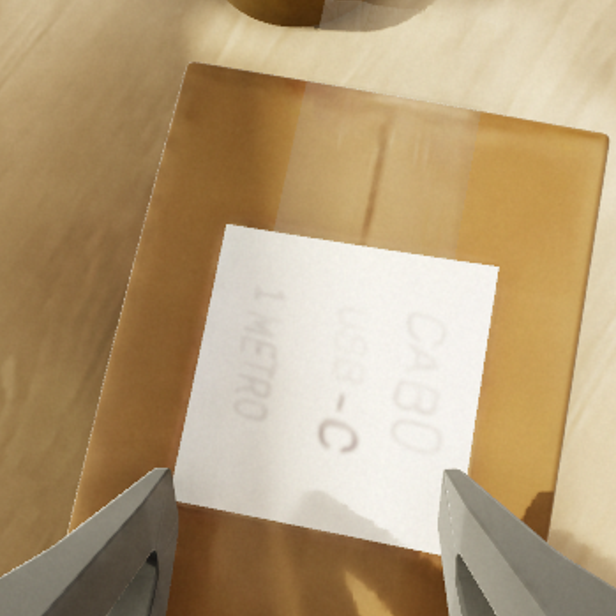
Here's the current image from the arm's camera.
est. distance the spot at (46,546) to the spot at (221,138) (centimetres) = 20.3
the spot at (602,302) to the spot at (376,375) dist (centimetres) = 17.5
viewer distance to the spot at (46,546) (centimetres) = 26.6
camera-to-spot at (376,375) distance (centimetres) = 15.0
